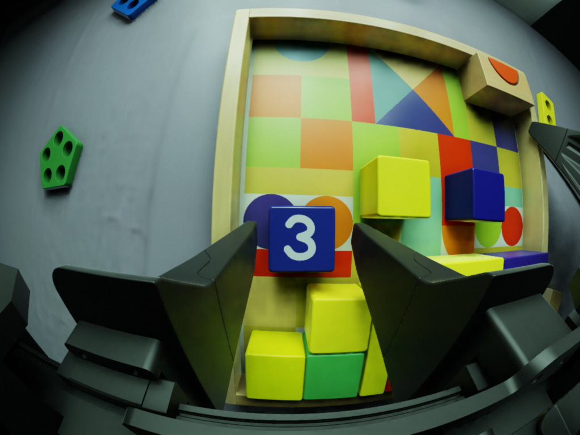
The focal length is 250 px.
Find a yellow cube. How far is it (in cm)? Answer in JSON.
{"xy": [382, 188], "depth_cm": 10.9}
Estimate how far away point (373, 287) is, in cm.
8.5
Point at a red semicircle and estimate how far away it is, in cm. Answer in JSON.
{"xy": [506, 75], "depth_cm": 11.3}
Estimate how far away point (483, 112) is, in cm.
14.2
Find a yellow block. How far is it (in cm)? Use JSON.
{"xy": [284, 357], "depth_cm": 10.6}
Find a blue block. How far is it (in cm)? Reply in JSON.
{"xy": [299, 244], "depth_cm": 10.8}
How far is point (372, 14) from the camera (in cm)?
14.9
